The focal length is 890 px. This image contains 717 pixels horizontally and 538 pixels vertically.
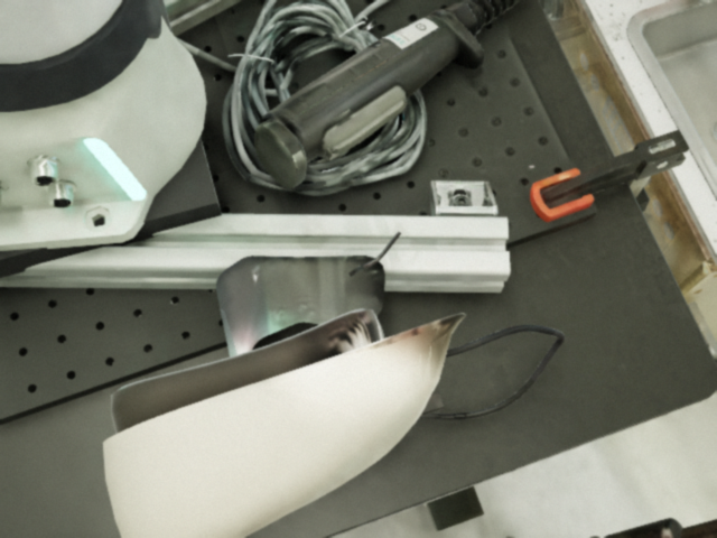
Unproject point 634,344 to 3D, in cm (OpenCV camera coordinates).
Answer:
(18.5, 5.1, 59.8)

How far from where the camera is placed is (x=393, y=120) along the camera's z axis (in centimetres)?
62.0

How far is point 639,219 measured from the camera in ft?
2.063

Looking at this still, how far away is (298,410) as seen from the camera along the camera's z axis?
42.1cm

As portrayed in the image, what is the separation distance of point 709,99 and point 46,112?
703 millimetres

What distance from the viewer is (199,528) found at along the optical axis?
416 mm

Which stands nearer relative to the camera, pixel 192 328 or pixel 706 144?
pixel 192 328

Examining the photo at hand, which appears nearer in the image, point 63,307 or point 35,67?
point 35,67

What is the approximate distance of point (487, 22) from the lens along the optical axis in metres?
0.652

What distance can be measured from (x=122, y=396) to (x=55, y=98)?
0.152m

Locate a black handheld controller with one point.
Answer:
(296, 121)

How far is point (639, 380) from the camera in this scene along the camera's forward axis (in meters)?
0.590

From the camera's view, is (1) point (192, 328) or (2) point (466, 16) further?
(2) point (466, 16)

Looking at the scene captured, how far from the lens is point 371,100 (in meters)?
0.586

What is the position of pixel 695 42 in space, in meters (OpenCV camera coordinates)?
(0.352, -0.237, 0.934)

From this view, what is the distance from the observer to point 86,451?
568 mm

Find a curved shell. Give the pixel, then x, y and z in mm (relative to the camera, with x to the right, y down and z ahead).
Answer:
(362, 383), at (2, 55, 430)

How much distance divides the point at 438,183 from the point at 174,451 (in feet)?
0.925

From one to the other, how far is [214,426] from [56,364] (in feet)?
0.663
